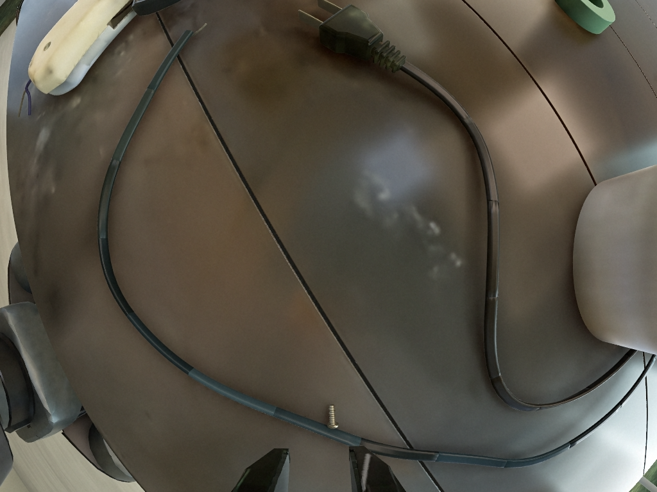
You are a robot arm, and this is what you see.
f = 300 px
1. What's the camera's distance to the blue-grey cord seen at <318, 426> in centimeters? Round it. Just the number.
10
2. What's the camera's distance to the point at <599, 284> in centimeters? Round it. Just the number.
9
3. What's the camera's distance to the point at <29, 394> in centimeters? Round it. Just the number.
15
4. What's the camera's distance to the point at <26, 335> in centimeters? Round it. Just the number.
17
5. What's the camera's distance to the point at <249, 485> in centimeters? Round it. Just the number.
5
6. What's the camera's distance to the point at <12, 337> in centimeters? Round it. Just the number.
15
